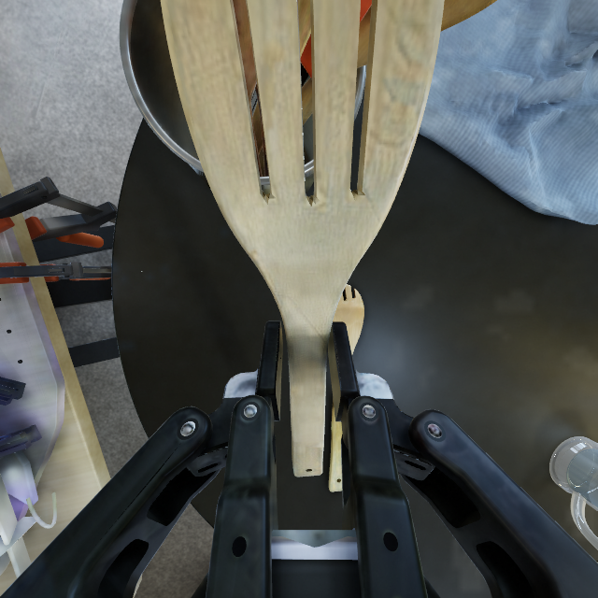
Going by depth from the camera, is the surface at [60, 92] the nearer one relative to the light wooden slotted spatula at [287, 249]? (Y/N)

N

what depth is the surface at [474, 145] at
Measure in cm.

about 31.0 centimetres

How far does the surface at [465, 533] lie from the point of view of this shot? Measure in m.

about 0.067 metres

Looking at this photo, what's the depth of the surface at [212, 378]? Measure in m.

about 0.322 metres

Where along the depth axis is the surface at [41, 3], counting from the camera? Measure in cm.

about 87.5 centimetres

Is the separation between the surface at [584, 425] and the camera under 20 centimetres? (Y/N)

N

